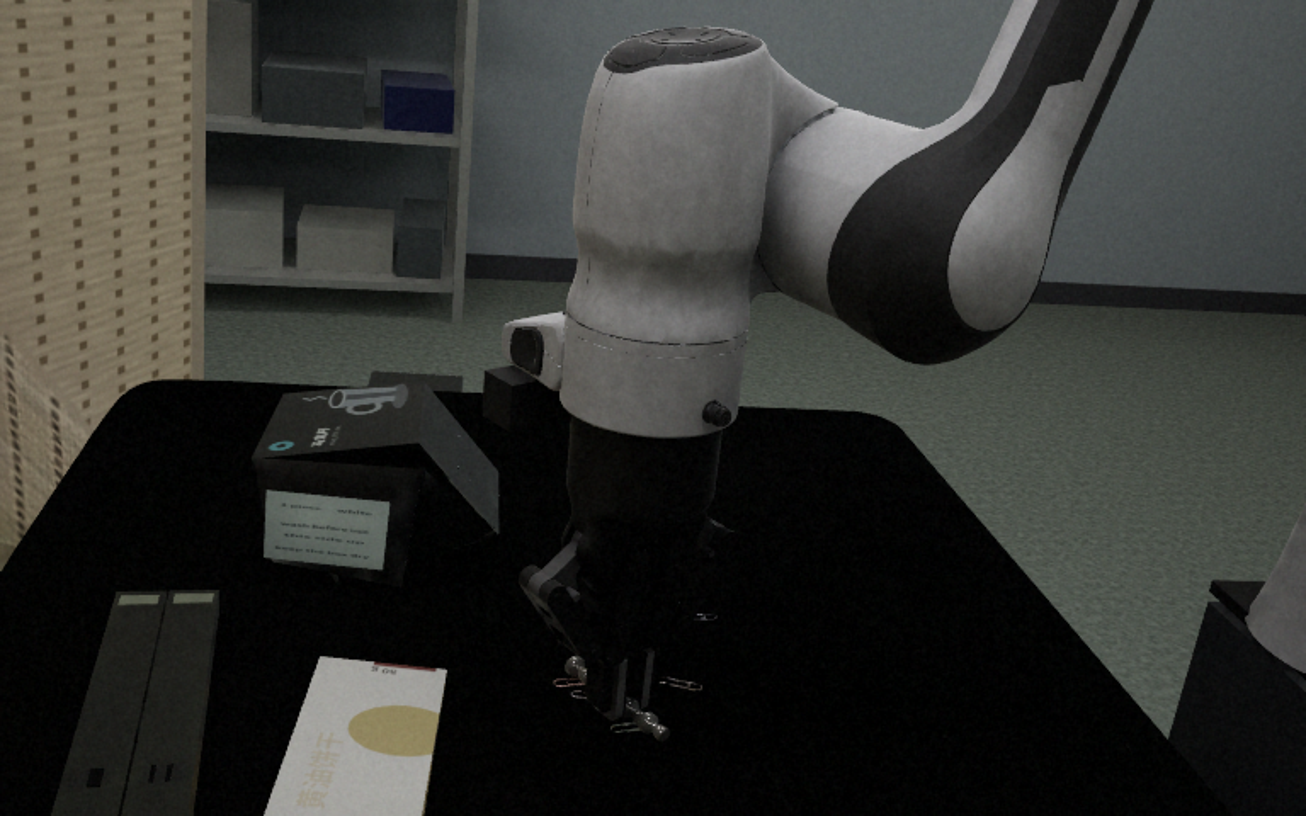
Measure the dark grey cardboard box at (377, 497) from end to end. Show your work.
Physical size ≈ 14.0 cm
Edges: (367, 386), (385, 584)
Size in the image = √((385 − 367)² + (584 − 386)²) = 199 px
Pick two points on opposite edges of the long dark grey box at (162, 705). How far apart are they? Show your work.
Physical size ≈ 6.5 cm
Edges: (85, 696), (205, 711)
Size in the image = √((205 − 85)² + (711 − 696)²) = 121 px
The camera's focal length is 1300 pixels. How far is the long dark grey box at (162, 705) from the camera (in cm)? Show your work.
Distance = focal length × physical size ÷ size in the image = 1300 × 6.5 ÷ 121 = 69.8 cm
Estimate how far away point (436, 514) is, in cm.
83.7
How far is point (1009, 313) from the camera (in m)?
0.563
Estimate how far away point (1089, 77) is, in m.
0.567
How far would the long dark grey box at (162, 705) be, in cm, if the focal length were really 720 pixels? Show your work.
Distance = focal length × physical size ÷ size in the image = 720 × 6.5 ÷ 121 = 38.7 cm
